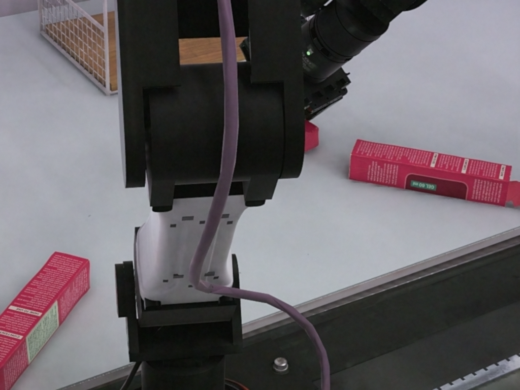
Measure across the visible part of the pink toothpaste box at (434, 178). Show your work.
Physical size: about 4.4 cm
Edges: (432, 194), (439, 153)
Apparent size = sqrt((439 - 432)^2 + (194 - 153)^2) = 42 px
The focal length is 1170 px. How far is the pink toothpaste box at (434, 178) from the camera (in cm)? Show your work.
Depth = focal length * physical size / apparent size = 1170 * 4.4 / 42 = 122.6 cm
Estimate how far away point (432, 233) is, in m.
1.14
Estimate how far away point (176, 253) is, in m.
0.71
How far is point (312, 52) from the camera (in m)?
1.16
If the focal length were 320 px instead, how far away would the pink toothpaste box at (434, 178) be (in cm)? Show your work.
Depth = focal length * physical size / apparent size = 320 * 4.4 / 42 = 33.5 cm
